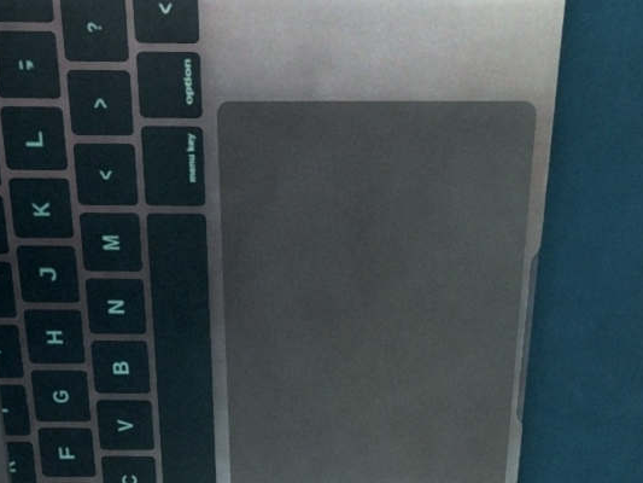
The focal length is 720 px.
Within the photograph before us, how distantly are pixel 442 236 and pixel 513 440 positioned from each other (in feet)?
0.226

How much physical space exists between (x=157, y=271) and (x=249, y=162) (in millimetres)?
41

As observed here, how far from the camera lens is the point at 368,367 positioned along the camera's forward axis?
210 millimetres

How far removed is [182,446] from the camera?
217mm

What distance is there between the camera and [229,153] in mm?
192

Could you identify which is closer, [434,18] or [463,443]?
[434,18]

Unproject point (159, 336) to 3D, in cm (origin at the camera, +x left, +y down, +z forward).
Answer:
(4.7, 2.7, 20.7)

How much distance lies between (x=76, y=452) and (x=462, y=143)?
146mm

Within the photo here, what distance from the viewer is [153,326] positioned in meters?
0.206

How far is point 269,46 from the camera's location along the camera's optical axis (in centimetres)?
18.4

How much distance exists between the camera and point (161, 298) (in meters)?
0.203

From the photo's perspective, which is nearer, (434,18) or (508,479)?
(434,18)

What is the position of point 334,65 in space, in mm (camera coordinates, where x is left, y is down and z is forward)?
(-3, -45, 186)

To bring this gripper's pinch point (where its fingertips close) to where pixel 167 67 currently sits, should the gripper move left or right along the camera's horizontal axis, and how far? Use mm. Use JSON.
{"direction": "left", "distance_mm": 36}

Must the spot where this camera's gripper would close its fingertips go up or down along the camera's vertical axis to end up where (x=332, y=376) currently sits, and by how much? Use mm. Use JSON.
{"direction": "down", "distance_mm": 20}

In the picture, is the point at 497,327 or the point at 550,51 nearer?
the point at 550,51

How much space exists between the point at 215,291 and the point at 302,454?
0.191 feet

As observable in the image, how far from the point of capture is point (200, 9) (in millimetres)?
182

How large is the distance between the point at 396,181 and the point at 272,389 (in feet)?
0.234

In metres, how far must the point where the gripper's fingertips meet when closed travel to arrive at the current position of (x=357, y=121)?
0.124

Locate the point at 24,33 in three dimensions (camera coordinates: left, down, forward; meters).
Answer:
(0.075, -0.053, 0.183)

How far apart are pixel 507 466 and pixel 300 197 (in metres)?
0.105

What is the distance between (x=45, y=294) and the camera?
20.3 cm

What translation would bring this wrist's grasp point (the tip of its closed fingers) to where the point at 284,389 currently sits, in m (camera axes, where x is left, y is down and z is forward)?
(0.007, 0.024, 0.135)

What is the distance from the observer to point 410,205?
0.644 feet
